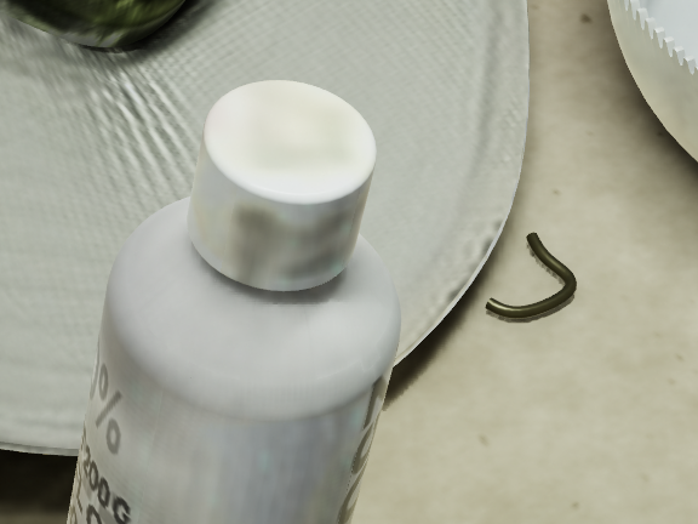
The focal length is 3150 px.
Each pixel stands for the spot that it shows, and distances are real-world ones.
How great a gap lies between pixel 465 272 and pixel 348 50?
0.228ft

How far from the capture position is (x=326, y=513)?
21.60 inches

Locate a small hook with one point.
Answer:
(550,262)

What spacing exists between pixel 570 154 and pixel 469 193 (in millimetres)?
48

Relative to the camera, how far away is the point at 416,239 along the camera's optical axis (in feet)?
2.37

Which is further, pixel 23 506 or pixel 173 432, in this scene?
pixel 23 506

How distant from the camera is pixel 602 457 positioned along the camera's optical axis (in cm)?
71.0

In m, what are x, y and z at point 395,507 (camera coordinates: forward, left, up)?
(0.690, -0.010, -0.054)

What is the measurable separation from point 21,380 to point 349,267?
14.3 centimetres

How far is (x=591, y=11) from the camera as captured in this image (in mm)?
818

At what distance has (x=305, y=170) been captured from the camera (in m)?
0.51

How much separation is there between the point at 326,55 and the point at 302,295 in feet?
0.80

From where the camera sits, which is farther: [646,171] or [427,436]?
[646,171]

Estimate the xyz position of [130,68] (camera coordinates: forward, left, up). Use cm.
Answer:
(73.4, 5.1, 4.5)

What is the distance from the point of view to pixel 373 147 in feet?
1.68

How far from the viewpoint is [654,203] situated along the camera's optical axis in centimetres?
77.2

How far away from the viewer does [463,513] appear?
2.270ft

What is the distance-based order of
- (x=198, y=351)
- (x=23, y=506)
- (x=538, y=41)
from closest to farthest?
1. (x=198, y=351)
2. (x=23, y=506)
3. (x=538, y=41)
